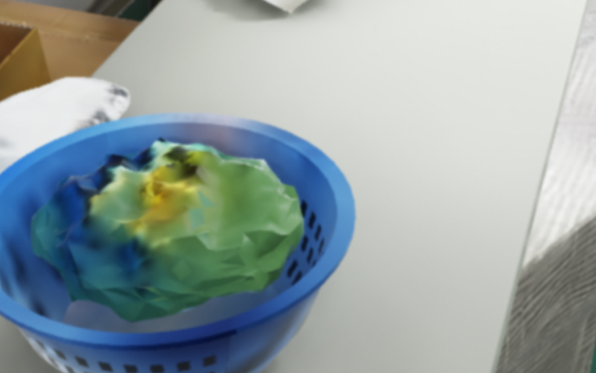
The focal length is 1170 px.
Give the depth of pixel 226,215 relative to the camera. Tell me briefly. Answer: Looks like 0.602 meters.
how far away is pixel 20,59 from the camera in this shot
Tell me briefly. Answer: It's 1.277 meters away.
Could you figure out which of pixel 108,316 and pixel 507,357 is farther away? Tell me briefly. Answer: That's pixel 507,357.
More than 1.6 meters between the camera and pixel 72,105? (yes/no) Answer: no
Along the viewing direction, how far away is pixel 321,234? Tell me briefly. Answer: Depth: 0.625 meters.
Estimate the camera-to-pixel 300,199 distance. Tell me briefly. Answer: Roughly 0.652 meters from the viewpoint.
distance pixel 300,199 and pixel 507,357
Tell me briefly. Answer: My estimate is 0.433 meters.
